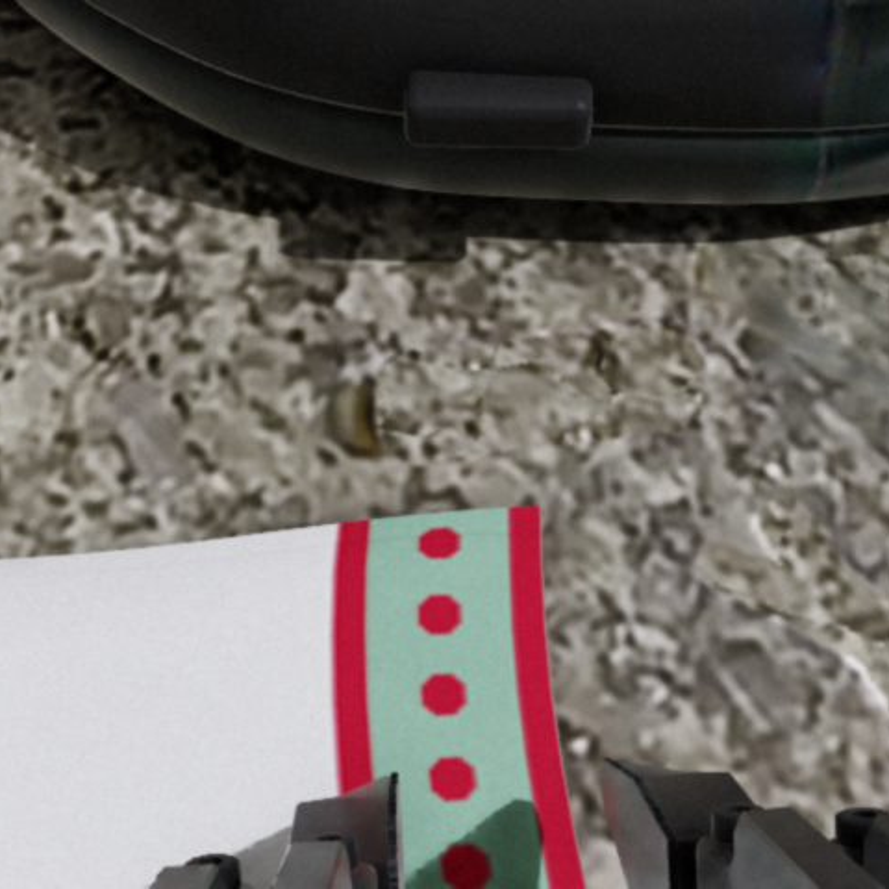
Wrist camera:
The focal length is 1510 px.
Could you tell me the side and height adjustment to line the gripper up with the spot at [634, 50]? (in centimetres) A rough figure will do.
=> right by 3 cm and up by 12 cm
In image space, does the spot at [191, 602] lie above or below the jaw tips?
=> above
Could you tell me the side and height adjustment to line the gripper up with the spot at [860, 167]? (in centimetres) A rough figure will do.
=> right by 8 cm and up by 10 cm
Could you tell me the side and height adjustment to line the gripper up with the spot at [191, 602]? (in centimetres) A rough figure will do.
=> left by 5 cm and up by 2 cm
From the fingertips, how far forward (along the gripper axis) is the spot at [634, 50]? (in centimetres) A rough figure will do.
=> 5 cm
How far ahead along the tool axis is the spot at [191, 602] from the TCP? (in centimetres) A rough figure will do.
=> 4 cm
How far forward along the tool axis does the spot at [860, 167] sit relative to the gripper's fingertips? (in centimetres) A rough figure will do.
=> 7 cm
